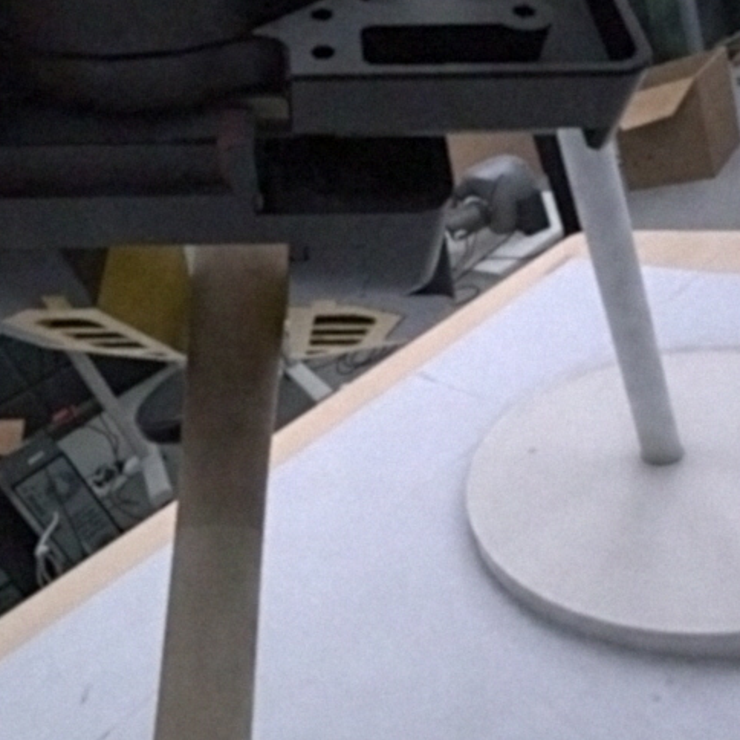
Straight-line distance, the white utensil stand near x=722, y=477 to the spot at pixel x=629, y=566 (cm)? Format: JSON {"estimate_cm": 6.5}
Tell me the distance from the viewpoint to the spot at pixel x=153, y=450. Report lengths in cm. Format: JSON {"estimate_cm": 193.8}
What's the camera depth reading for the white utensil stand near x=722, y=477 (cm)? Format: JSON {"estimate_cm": 30.3}
